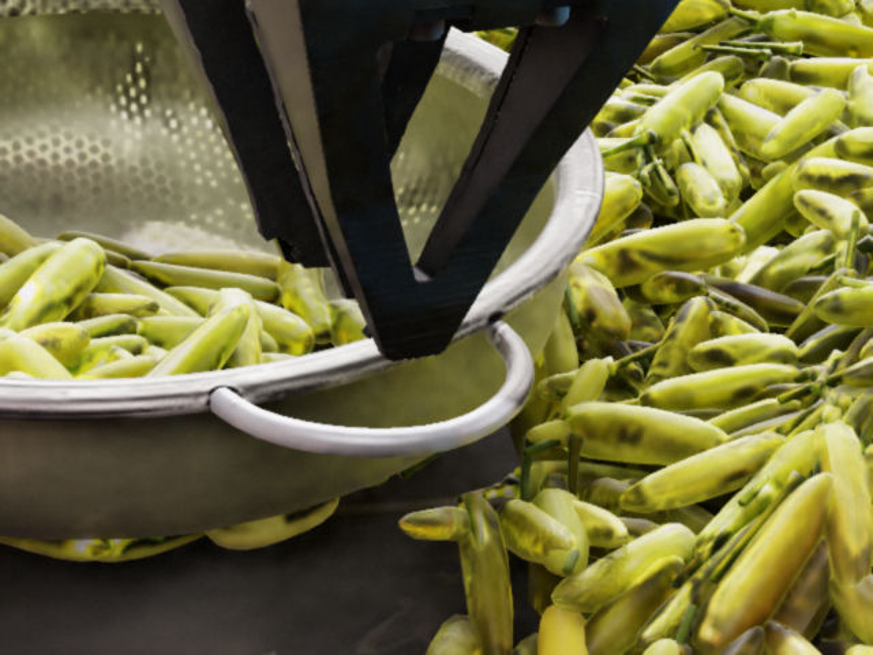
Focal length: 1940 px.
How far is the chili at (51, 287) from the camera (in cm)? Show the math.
True size: about 1.4 cm
Edge pixels: (35, 271), (73, 309)
Size in the image = sqrt((73 - 35)^2 + (309 - 271)^2) = 54 px
Distance = focal length * true size / size in the image = 1940 * 1.4 / 54 = 50.3 cm
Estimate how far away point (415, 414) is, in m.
0.419
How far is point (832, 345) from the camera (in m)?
0.479
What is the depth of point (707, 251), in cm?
51.4
